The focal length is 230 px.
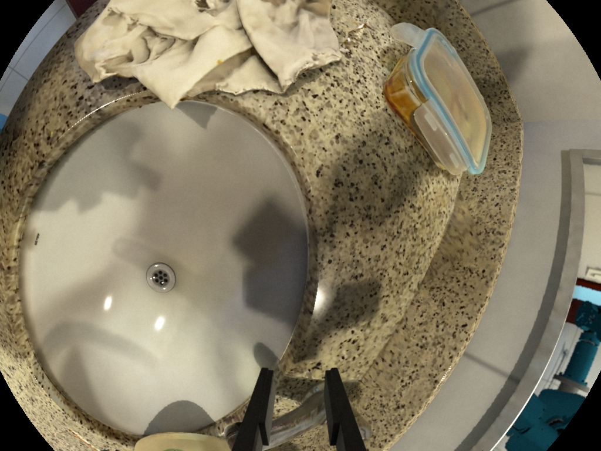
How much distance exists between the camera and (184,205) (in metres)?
0.289

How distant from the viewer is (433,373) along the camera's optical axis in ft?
0.668

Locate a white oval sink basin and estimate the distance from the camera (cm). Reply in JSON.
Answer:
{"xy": [214, 235], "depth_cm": 31.2}

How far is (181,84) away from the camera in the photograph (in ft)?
0.415

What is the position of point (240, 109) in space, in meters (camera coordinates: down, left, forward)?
(-0.100, 0.051, 0.176)

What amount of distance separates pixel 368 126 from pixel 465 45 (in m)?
0.222

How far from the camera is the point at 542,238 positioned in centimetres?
17.2

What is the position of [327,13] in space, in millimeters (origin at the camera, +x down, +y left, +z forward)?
(-239, -30, 180)

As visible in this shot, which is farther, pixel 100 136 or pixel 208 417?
pixel 208 417

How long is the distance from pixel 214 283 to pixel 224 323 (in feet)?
0.205

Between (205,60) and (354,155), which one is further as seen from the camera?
(354,155)

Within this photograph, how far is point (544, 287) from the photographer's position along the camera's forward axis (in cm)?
14.9

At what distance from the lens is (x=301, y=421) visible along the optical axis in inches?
6.20

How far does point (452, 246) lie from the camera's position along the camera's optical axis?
0.277m

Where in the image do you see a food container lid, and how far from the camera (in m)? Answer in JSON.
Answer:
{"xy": [456, 134], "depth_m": 0.192}

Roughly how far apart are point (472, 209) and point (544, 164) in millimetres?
150

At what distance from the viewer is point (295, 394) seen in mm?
234

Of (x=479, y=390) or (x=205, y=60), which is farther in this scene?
(x=479, y=390)

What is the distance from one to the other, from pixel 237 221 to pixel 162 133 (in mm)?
148
